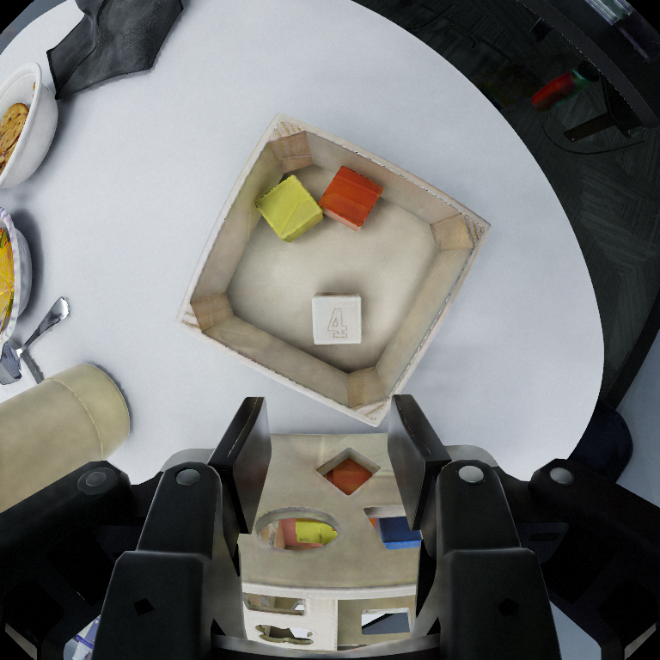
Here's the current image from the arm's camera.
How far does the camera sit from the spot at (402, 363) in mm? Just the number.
169

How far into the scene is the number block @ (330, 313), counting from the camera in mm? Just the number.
183

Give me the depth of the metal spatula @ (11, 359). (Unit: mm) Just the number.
219

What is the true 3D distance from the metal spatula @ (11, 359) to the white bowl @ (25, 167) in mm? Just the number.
218

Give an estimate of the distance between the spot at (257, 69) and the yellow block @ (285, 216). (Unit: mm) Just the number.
143

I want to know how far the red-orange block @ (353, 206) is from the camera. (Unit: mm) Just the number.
169

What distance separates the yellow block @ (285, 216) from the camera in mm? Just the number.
172

